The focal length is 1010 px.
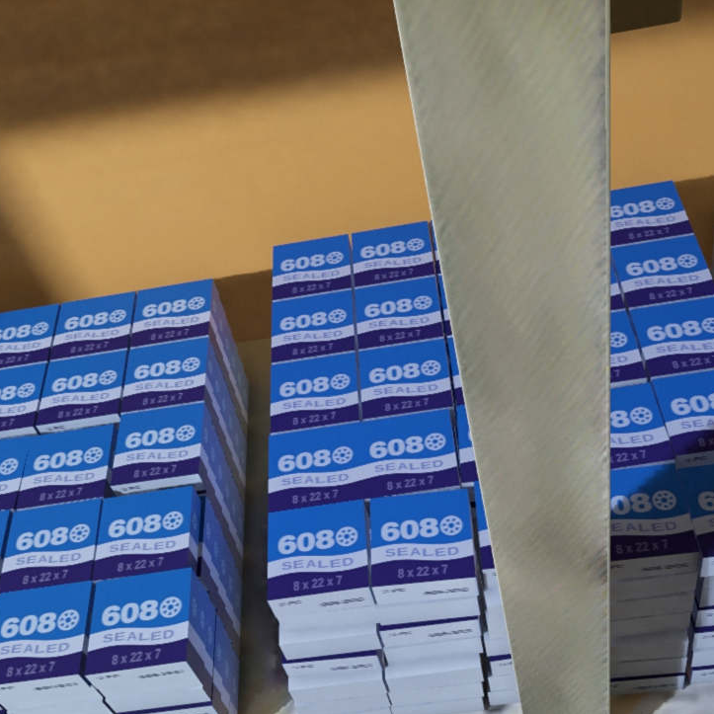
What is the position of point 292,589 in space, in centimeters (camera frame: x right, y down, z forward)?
(-2.7, 9.8, 42.9)

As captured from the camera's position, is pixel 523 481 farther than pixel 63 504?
No

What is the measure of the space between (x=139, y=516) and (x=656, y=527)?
24.3 cm

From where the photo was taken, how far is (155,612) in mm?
460

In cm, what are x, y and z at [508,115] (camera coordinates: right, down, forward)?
(3.2, -5.2, 21.7)

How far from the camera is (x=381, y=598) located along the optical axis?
430mm

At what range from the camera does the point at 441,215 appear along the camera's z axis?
0.237m

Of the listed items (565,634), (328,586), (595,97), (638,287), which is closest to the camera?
(595,97)

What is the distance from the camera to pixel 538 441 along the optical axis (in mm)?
300

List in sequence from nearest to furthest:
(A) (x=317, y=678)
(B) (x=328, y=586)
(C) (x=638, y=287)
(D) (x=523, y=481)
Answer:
1. (D) (x=523, y=481)
2. (B) (x=328, y=586)
3. (A) (x=317, y=678)
4. (C) (x=638, y=287)

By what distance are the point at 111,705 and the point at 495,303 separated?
0.313 metres

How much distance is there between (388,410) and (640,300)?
0.450ft

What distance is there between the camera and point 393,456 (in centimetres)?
46.5

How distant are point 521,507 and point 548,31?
0.166m

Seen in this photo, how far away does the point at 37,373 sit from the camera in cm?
57.6

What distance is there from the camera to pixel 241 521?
1.905 ft

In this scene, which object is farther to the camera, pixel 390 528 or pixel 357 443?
pixel 357 443

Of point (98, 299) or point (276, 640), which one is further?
point (98, 299)

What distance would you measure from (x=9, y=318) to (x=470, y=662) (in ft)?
1.124

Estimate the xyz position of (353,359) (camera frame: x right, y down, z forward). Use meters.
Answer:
(-0.002, 0.001, 0.509)

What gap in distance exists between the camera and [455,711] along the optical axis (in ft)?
1.603

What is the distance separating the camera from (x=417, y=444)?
467 millimetres
